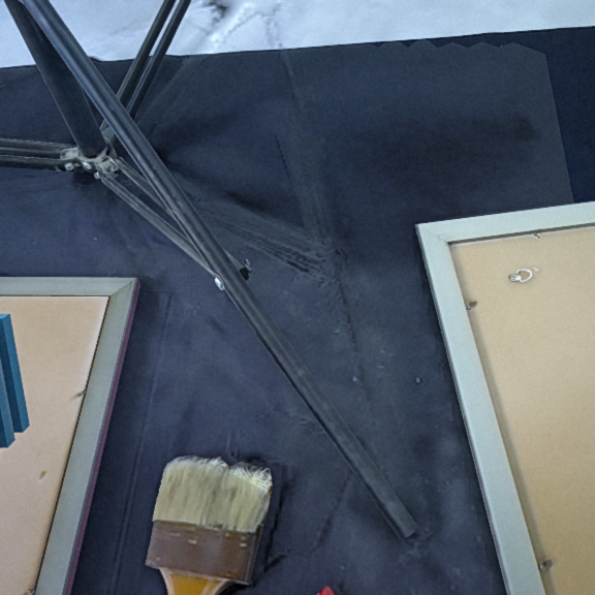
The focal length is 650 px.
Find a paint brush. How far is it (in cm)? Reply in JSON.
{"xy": [195, 528], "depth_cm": 45.8}
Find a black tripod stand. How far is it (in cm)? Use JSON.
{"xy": [65, 54], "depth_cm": 45.2}
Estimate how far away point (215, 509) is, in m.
0.46
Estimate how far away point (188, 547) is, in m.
0.45
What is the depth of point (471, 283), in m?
0.57
